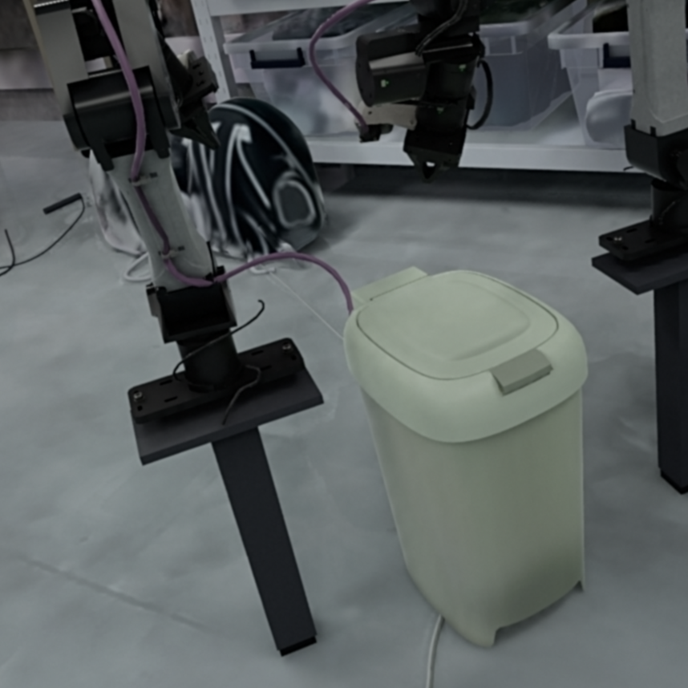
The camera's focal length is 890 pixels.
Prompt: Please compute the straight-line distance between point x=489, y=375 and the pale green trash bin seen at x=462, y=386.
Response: About 3.2 centimetres.

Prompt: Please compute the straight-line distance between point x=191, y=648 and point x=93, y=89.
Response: About 80.2 centimetres.

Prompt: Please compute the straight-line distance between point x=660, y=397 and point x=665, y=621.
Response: About 31.3 centimetres.

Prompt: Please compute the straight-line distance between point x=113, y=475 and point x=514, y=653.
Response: About 81.6 centimetres.

